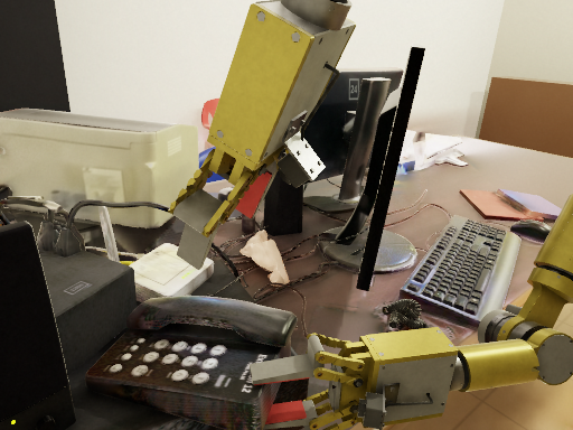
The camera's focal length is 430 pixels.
depth of the black handset @ column 272, row 324	0.467 m
measured distance the black handset @ column 272, row 324 to the white papers @ column 452, row 159	1.600 m
measured distance the point at column 1, row 167 to the black keyboard @ column 465, row 280	0.940 m
the salmon notebook @ column 485, row 205 depth from viewpoint	1.308 m
